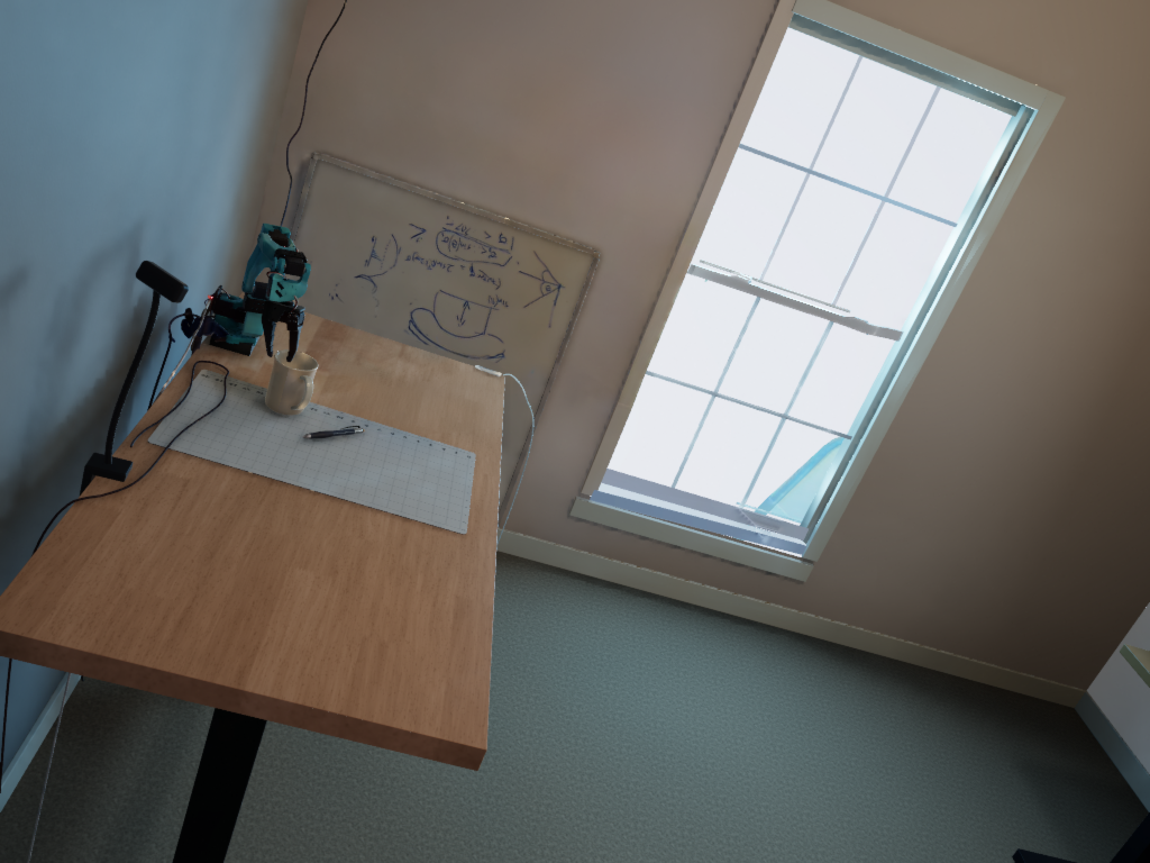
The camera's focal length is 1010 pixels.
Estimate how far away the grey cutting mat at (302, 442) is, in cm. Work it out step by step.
True size ~ 47.7 cm
Endpoints: (207, 415), (471, 492)
Size in the image = sqrt((471 - 207)**2 + (492 - 415)**2) = 275 px
Distance from the camera = focal length * true size / size in the image = 1010 * 47.7 / 275 = 175.2 cm
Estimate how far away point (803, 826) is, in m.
2.732
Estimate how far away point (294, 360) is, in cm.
187.2
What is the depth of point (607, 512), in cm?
336.1
